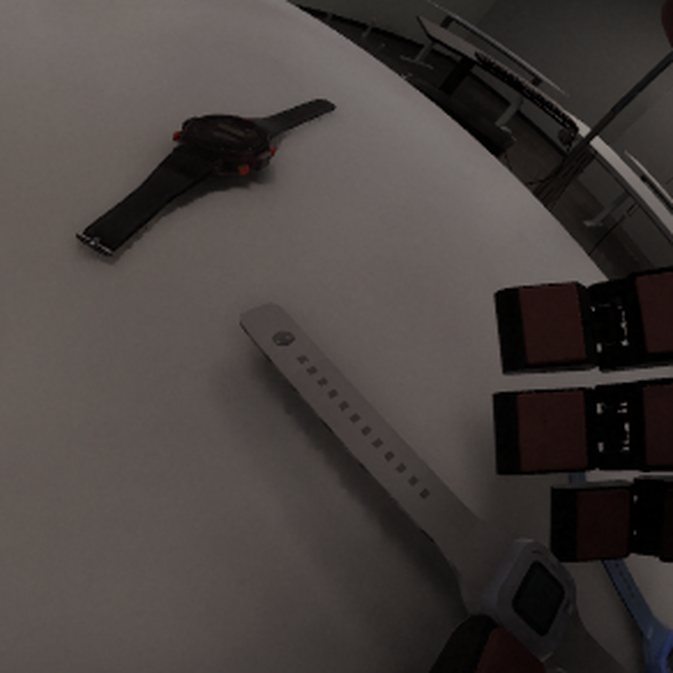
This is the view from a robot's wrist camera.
distance from camera to the white watch at pixel (540, 595):
9.9 cm.
camera depth of the blue watch at pixel (669, 651):
12.2 cm.
farther of the surface at (74, 411) and the black watch at pixel (245, 137):
The black watch at pixel (245, 137).
the surface at (250, 605) z distance from camera:
10.2 cm.
